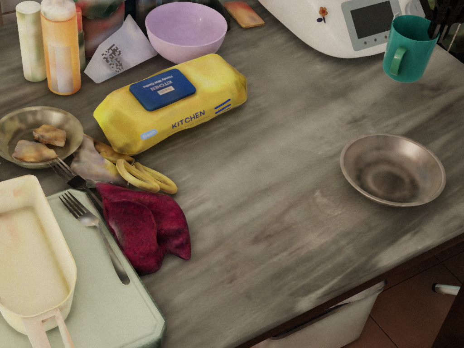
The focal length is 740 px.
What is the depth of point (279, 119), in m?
1.286
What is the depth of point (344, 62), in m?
1.430
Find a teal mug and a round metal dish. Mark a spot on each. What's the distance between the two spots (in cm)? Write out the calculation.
Teal mug: at (410, 65), depth ≈ 129.7 cm
Round metal dish: at (410, 167), depth ≈ 121.9 cm
Gap in the image plane ≈ 18.2 cm
Depth gap = 129.7 - 121.9 = 7.8 cm
Straight-line distance = √(gap in the image plane² + depth gap²) = √(18.2² + 7.8²) = 19.8 cm
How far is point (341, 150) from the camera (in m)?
1.241
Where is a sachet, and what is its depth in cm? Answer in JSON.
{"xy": [242, 18], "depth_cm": 149.9}
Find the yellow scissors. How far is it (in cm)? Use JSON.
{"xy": [143, 172], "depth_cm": 112.6}
